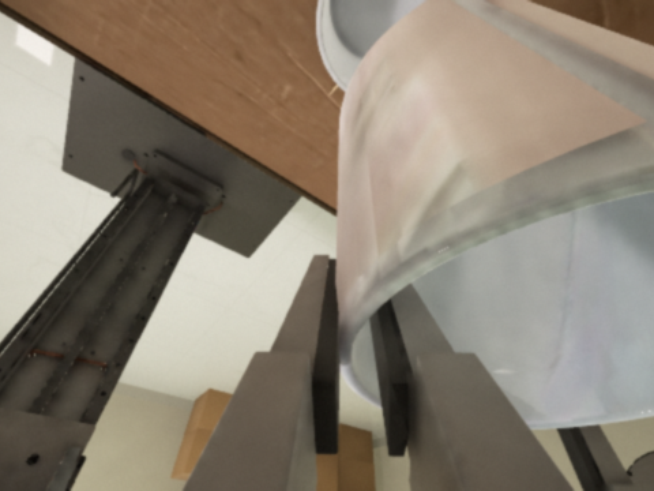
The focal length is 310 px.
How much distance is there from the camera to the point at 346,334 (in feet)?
0.165

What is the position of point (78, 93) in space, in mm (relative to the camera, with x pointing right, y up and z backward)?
(-495, 302, -608)

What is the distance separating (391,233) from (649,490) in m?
0.324

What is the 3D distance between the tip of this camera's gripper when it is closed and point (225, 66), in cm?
26.8

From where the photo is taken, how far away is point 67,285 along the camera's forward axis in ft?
1.553

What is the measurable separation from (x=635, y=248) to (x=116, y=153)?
33.99 inches

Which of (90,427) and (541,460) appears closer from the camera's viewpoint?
(541,460)

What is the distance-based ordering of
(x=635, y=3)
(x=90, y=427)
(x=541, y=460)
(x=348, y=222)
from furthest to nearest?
(x=90, y=427)
(x=635, y=3)
(x=348, y=222)
(x=541, y=460)

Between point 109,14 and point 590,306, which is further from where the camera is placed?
point 109,14

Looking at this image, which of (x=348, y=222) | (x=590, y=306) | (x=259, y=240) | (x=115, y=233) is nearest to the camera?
(x=348, y=222)

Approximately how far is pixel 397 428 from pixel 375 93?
7.2 cm

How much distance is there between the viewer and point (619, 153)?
0.030 m

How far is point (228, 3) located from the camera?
0.780ft

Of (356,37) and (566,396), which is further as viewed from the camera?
(356,37)

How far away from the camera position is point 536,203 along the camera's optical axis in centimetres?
3.1

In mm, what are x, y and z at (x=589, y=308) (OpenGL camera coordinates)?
(75, -18, -87)

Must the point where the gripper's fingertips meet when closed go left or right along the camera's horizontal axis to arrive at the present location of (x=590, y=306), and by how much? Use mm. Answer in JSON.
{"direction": "right", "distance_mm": 68}

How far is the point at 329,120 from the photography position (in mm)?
300

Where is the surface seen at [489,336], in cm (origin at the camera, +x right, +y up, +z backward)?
(5.2, -2.9, -9.9)

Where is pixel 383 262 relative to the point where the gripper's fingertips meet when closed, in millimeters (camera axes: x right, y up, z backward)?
(1, 7, 39)

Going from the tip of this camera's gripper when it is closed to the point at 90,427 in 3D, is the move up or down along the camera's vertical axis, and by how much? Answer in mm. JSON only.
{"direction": "down", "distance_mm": 217}

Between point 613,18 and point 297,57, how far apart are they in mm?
247

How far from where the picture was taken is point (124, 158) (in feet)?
2.327

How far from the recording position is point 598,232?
9.1cm

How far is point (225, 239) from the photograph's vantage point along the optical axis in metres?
0.885

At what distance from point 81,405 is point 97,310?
0.445 ft

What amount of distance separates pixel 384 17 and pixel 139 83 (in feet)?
0.735
